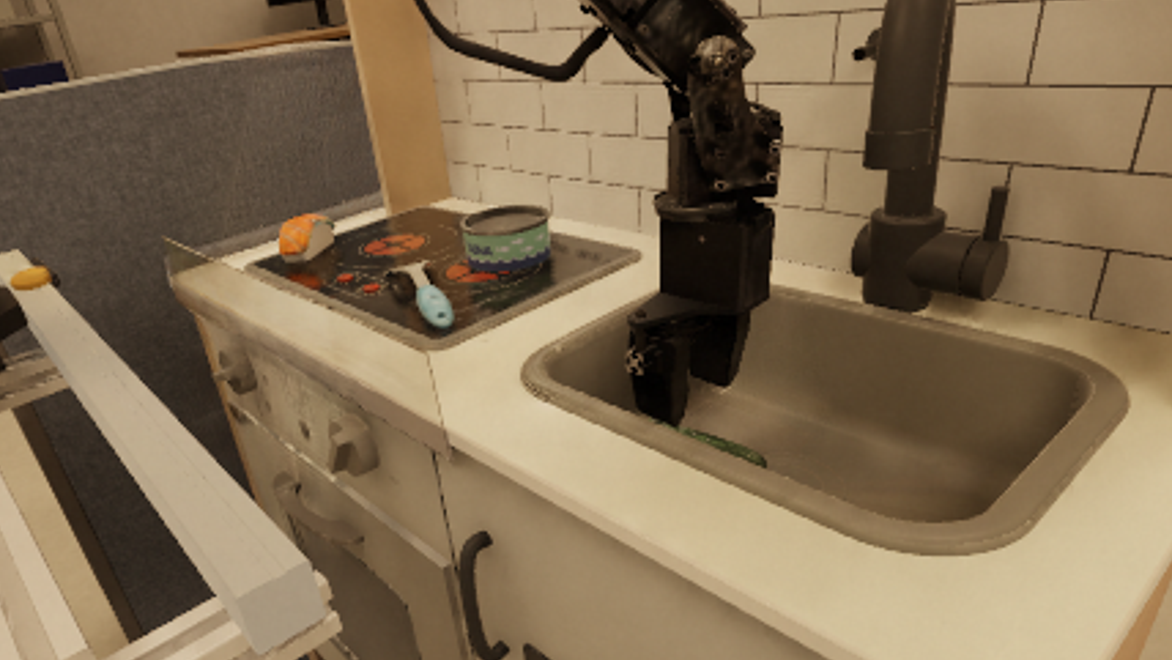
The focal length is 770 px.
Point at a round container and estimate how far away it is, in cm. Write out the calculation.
Pixel: (507, 236)
Edges: (462, 238), (549, 238)
Size in pixels = 549 - 462 = 87 px
Real size ≈ 6.2 cm
Depth = focal length × real size / size in pixels = 770 × 6.2 / 87 = 54.9 cm
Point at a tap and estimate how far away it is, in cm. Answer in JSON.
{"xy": [987, 247], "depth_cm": 38.3}
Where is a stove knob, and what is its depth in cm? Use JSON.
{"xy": [354, 434], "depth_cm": 47.2}
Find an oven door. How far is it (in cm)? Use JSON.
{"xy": [423, 639], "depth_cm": 54.5}
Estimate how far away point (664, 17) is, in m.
0.313
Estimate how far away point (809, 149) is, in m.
0.470
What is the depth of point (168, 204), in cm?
78.8
